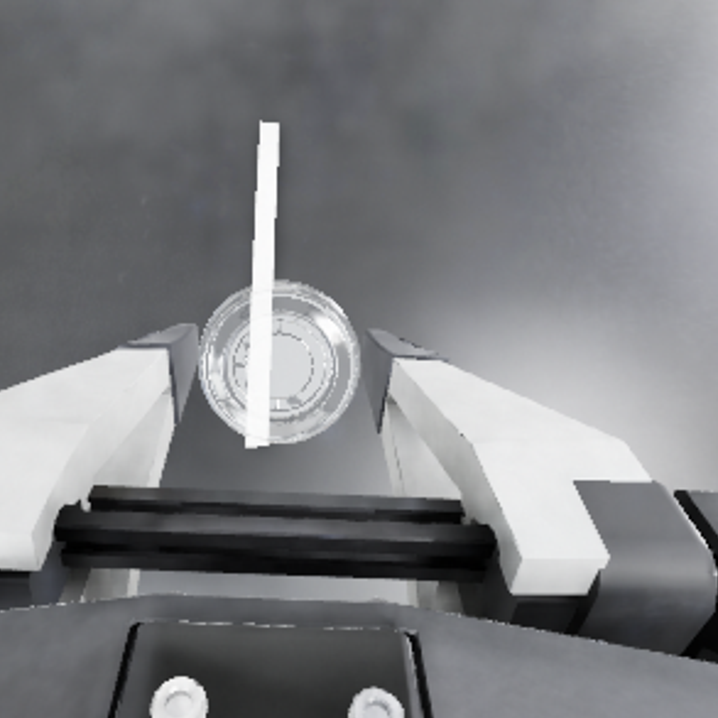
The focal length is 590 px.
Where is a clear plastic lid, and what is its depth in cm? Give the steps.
Location: (280, 368)
Edge pixels: (279, 279), (279, 442)
Size in the image = 442 - 279 = 163 px
Real size ≈ 4.6 cm
Distance = focal length × real size / size in the image = 590 × 4.6 / 163 = 16.7 cm
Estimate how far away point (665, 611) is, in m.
0.076
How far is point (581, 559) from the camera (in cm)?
7.3
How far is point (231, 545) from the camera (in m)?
0.087
